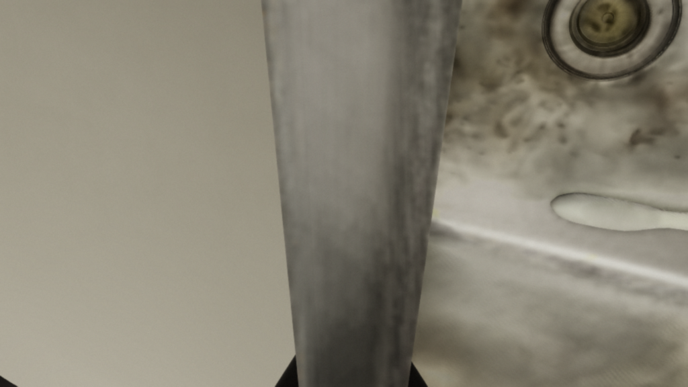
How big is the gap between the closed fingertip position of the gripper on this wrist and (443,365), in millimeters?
379

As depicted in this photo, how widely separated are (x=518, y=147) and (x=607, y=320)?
0.19 m

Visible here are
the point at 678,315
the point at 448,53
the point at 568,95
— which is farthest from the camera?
the point at 678,315

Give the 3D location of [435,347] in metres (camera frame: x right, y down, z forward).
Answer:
(0.086, 0.145, 0.478)

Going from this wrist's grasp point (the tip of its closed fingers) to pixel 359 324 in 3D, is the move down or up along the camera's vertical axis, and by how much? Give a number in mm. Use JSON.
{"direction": "up", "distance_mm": 24}

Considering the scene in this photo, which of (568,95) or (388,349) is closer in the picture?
(388,349)

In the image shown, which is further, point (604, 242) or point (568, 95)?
point (604, 242)

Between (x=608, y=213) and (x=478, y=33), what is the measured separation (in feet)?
0.72

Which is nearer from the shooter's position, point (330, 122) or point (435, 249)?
point (330, 122)

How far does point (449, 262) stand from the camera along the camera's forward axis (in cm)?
56.4

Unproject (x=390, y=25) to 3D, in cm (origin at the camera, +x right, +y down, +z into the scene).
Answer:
(0.2, -0.9, 2.6)

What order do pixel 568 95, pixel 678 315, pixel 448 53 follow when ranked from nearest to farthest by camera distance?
pixel 448 53, pixel 568 95, pixel 678 315

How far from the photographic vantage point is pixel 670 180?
486mm

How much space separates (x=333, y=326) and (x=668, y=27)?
48.9 cm

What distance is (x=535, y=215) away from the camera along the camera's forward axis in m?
0.55

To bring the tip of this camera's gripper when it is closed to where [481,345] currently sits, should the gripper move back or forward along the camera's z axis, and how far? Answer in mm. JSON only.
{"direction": "forward", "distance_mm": 365}

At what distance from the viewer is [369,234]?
35mm

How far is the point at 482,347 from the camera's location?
1.574ft

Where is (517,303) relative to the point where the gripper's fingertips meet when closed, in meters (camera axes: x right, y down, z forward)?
(0.177, 0.078, 0.405)

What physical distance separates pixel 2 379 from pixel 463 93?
0.44m

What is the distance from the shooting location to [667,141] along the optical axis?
470mm

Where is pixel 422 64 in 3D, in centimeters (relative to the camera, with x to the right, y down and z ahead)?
(0.4, -0.7, 2.7)

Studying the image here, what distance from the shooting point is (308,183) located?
0.04 metres

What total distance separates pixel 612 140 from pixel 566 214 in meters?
0.09

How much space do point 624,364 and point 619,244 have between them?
128mm

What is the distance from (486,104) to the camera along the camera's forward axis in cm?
51.2

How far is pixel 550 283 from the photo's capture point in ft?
1.78
